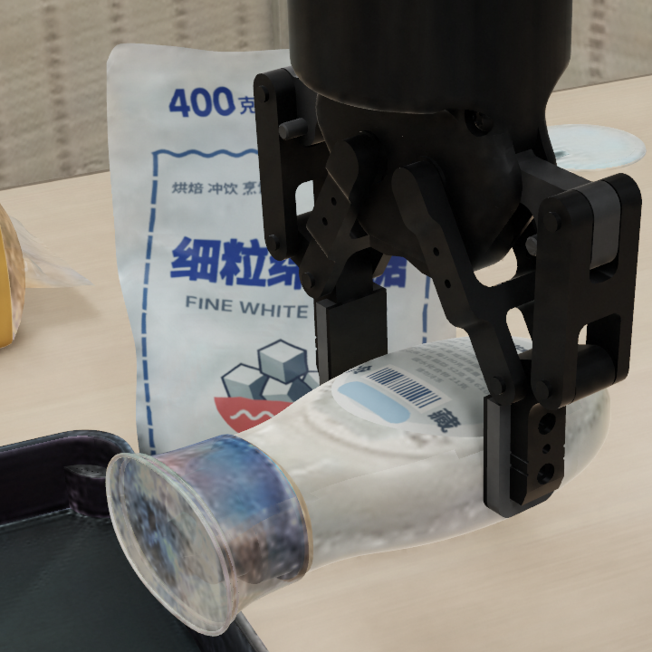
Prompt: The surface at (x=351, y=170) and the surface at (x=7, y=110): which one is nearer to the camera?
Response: Should be the surface at (x=351, y=170).

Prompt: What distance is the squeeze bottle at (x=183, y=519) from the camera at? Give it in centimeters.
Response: About 46.9 cm.

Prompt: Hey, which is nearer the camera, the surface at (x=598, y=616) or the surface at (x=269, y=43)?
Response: The surface at (x=598, y=616) is the nearer one.

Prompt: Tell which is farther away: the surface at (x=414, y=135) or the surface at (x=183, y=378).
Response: The surface at (x=183, y=378) is further.

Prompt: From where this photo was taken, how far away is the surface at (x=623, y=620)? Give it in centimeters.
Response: It's roughly 62.9 cm from the lens.

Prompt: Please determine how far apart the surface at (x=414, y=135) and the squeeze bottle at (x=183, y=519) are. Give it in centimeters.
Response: About 11.9 cm, straight-line.

